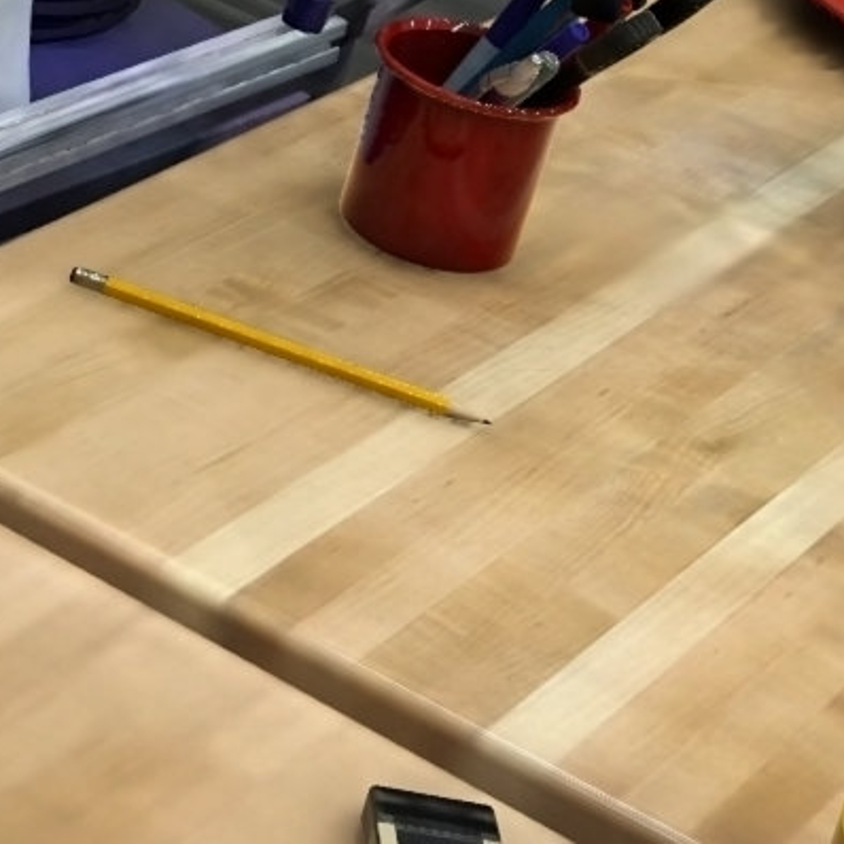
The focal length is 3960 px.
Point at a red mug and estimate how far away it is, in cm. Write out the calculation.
Position in the image: (437, 183)
Edges: (367, 112), (538, 183)
Span in the image = sqrt((538 - 367)^2 + (183 - 112)^2) = 185 px
Real span ≈ 7.9 cm
Depth = focal length * real span / span in the image = 3960 * 7.9 / 185 = 169.1 cm
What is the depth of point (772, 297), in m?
1.74
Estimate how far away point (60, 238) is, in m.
1.61
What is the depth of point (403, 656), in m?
1.38
